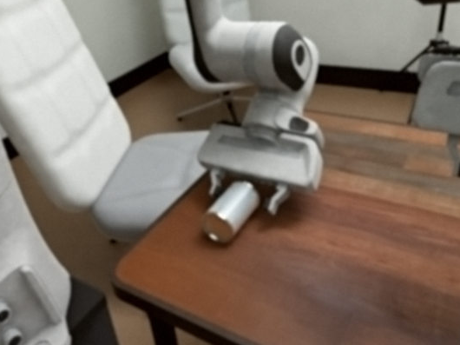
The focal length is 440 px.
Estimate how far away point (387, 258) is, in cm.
59.2
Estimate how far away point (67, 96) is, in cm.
141.8
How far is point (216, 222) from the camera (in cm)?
64.6
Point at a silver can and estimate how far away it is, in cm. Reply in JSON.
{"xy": [224, 214], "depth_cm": 63.3}
